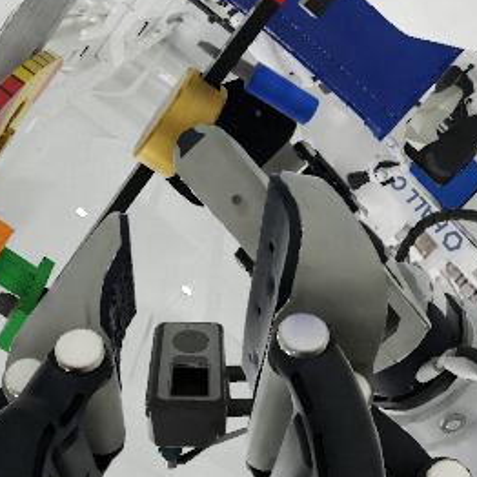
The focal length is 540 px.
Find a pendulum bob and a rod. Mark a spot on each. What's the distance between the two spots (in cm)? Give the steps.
Pendulum bob: pixel (162, 131), depth ≈ 17.8 cm
Rod: pixel (235, 40), depth ≈ 17.7 cm
Offset across the image ≈ 4.0 cm
Depth offset = 17.8 - 17.7 = 0.1 cm
Straight-line distance = √(offset across the image² + depth offset²) = √(4.0² + 0.1²) = 4.0 cm
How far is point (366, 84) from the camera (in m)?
1.198
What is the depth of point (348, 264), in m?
0.084
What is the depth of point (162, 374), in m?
0.249
